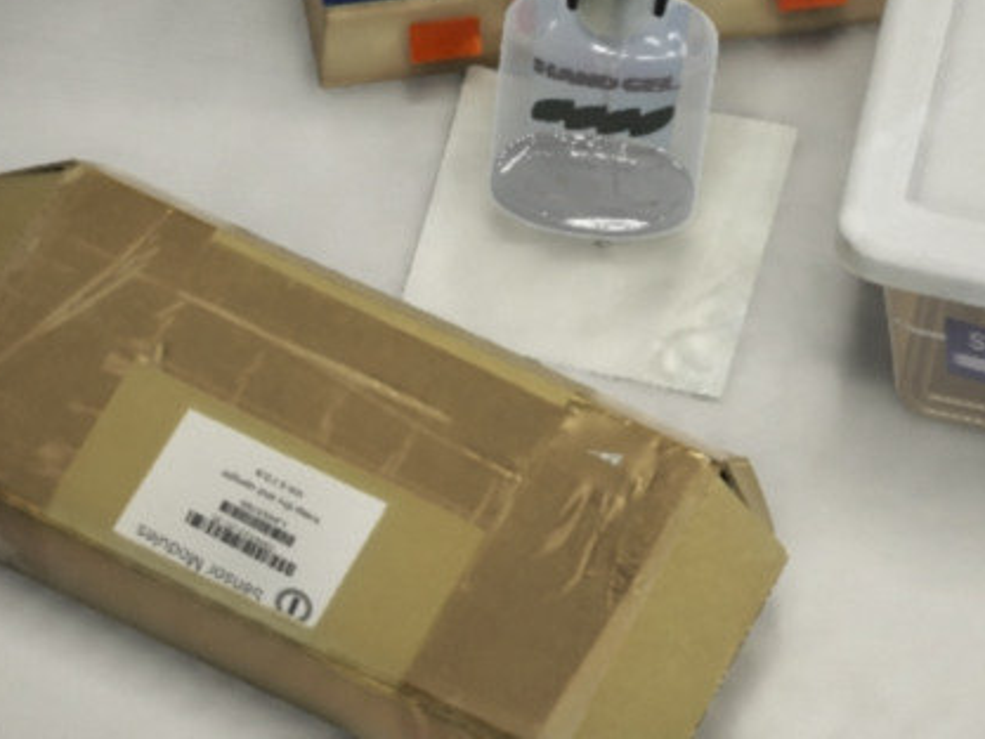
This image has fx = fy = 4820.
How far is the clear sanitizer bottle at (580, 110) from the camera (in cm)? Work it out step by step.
True size ≈ 7.2 cm
Opposite edges: (496, 101), (706, 124)
Size in pixels = √((706 − 496)² + (124 − 101)²) = 211 px
Distance from the camera = focal length × true size ÷ size in pixels = 4820 × 7.2 ÷ 211 = 164.5 cm
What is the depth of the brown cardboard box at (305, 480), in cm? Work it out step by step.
True size ≈ 13.8 cm
Opposite edges: (219, 670), (391, 295)
Size in pixels = √((391 − 219)² + (670 − 295)²) = 413 px
Distance from the camera = focal length × true size ÷ size in pixels = 4820 × 13.8 ÷ 413 = 161.1 cm
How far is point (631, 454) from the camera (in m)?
1.59
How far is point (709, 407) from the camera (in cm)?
167.6
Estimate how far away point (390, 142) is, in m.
1.74
